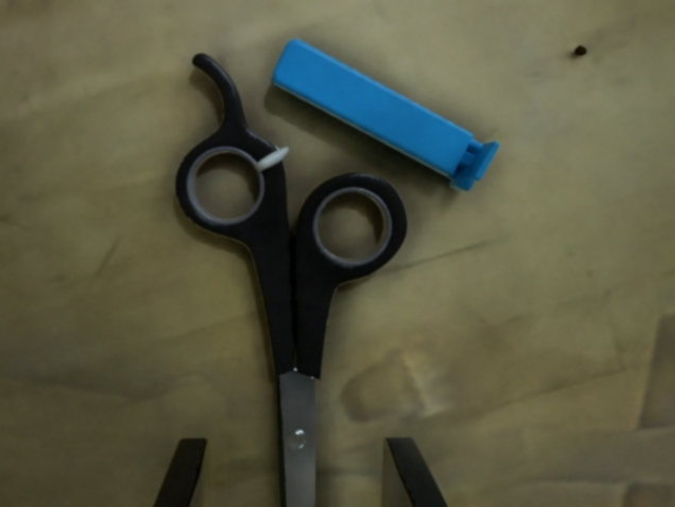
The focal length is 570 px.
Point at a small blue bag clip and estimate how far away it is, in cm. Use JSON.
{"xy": [373, 115], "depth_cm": 14.5}
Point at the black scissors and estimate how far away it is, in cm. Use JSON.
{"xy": [310, 299], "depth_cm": 15.3}
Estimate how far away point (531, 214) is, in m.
0.158
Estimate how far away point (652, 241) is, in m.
0.158
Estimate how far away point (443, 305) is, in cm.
16.1
